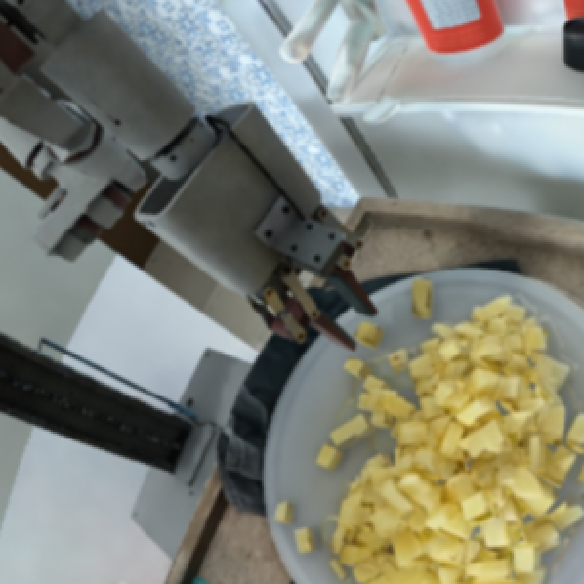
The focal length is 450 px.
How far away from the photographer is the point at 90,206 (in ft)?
1.527

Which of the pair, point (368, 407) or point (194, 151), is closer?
point (194, 151)

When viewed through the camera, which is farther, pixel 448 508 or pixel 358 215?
pixel 358 215

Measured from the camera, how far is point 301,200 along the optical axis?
0.906 ft

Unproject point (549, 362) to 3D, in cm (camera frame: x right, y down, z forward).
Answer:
(18.6, 4.5, 28.3)

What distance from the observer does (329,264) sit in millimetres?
262

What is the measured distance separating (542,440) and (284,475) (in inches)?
8.84

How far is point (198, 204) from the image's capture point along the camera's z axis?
0.754 feet

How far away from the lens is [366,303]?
358 mm

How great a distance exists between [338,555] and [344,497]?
1.91 inches

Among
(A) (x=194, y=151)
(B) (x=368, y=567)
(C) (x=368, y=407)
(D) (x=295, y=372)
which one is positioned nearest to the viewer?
(A) (x=194, y=151)

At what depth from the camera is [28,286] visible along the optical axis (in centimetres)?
100.0

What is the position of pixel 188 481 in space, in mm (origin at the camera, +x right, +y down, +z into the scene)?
(-282, 467, 1056)

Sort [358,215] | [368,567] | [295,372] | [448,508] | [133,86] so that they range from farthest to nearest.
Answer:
[358,215]
[295,372]
[368,567]
[448,508]
[133,86]

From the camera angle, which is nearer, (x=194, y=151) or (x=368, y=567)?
(x=194, y=151)

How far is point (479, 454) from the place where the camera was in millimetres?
255

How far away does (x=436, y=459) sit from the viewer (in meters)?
0.269

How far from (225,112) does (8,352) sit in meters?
0.778

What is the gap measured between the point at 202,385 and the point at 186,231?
1.060m

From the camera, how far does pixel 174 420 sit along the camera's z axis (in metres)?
1.055

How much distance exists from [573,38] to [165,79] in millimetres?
232

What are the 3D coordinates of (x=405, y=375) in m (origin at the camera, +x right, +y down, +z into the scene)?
(0.094, 0.069, 0.357)

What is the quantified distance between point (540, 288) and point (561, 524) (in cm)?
19.3
